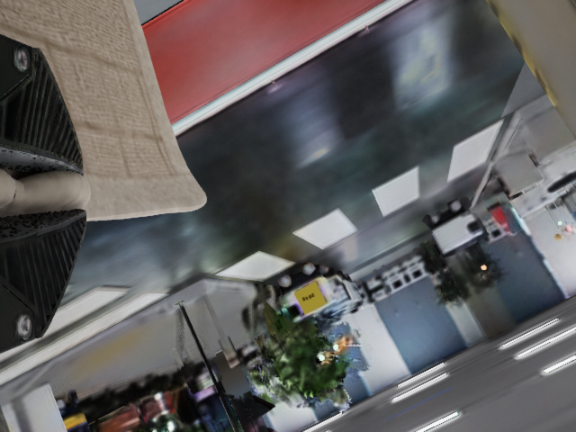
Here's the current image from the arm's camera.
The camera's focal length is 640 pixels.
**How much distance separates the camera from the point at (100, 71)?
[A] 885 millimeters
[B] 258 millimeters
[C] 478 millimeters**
B

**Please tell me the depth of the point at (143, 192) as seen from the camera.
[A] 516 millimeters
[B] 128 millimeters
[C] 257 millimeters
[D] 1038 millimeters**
C

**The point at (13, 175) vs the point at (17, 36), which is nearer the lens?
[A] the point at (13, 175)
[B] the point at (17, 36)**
A

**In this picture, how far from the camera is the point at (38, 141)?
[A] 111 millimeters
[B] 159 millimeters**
B

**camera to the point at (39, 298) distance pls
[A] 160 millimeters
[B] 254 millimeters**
A

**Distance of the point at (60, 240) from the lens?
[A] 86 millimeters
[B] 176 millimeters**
B

